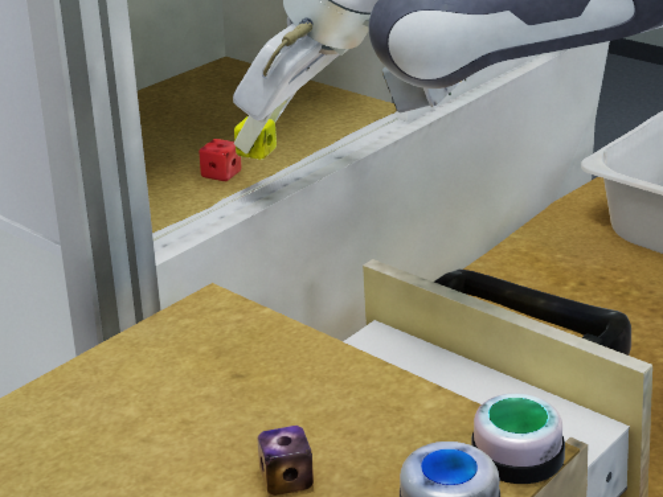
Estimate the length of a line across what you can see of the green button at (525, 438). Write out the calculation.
True size ≈ 6.9 cm
Edge pixels: (471, 438), (563, 438)
Size in the image = 563 - 471 = 92 px
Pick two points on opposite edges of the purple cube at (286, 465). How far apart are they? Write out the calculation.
True size ≈ 4.7 cm
Edge pixels: (279, 428), (291, 492)
Size in the image = √((291 - 279)² + (492 - 428)²) = 65 px
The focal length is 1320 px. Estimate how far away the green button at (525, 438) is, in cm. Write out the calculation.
Depth = focal length × true size / size in the image = 1320 × 6.9 / 92 = 99.0 cm
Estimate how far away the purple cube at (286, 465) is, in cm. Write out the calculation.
Depth = focal length × true size / size in the image = 1320 × 4.7 / 65 = 95.4 cm
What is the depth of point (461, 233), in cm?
170.6
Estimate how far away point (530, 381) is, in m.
1.275
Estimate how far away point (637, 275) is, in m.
1.692
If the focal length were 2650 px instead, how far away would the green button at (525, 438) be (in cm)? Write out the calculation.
Depth = focal length × true size / size in the image = 2650 × 6.9 / 92 = 198.8 cm
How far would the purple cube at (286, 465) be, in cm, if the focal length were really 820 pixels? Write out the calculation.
Depth = focal length × true size / size in the image = 820 × 4.7 / 65 = 59.3 cm
